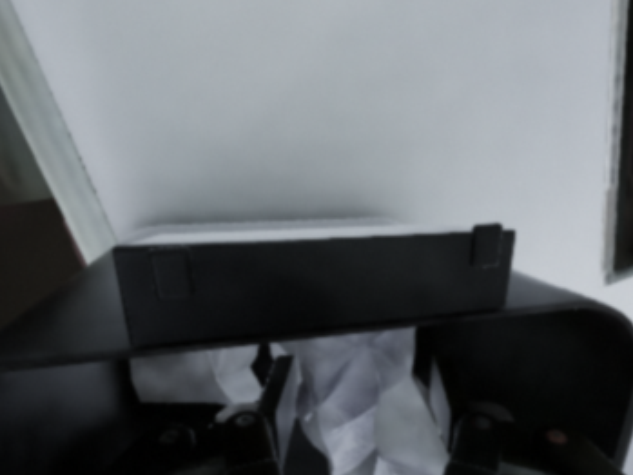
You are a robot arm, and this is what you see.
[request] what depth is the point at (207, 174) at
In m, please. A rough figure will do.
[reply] Roughly 0.24m.
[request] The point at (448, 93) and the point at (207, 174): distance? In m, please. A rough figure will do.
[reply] Roughly 0.14m.
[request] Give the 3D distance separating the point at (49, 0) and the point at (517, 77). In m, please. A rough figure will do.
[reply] Roughly 0.24m.
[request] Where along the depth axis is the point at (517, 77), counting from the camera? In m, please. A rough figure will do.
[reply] Roughly 0.26m.
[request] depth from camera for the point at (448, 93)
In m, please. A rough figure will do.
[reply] Roughly 0.26m.
